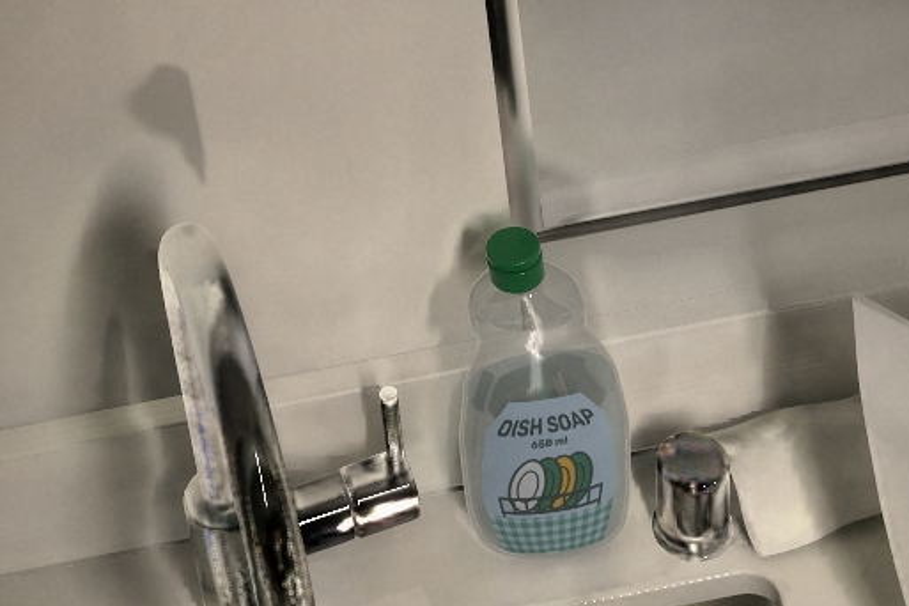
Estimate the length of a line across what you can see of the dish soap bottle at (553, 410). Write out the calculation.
Actual span ≈ 9.1 cm
Endpoints: (461, 410), (627, 410)
Span in the image = 627 - 461 = 166 px
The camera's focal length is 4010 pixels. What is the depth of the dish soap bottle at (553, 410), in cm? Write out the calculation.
Depth = focal length × actual span / span in the image = 4010 × 9.1 / 166 = 219.8 cm
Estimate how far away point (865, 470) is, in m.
2.246
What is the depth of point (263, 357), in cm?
220.3
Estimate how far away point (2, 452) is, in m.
2.195
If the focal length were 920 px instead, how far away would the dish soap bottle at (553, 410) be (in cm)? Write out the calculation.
Depth = focal length × actual span / span in the image = 920 × 9.1 / 166 = 50.4 cm
